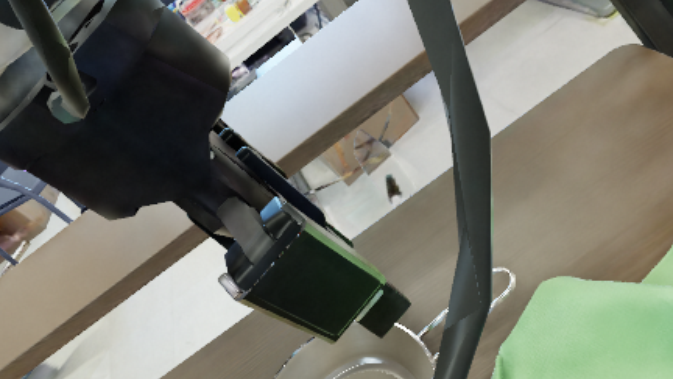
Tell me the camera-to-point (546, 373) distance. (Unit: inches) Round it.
12 inches
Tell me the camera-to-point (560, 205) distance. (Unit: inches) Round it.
15 inches
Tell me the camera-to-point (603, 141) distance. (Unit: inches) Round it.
15 inches
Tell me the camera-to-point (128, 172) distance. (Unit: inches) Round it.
7 inches
